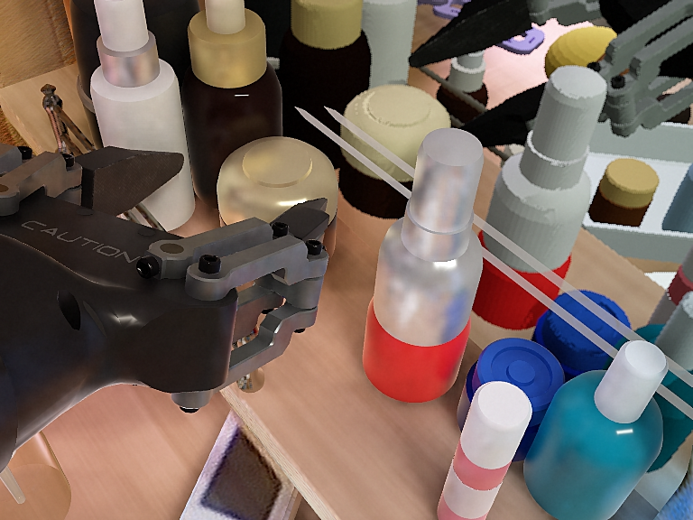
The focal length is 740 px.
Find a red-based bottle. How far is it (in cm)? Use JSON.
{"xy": [435, 337], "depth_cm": 25.2}
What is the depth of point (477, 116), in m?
0.241
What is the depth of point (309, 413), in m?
0.277
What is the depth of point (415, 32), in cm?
24.7
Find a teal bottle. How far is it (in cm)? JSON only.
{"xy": [571, 478], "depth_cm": 23.2}
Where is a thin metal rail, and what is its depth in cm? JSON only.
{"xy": [55, 113], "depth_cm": 34.5}
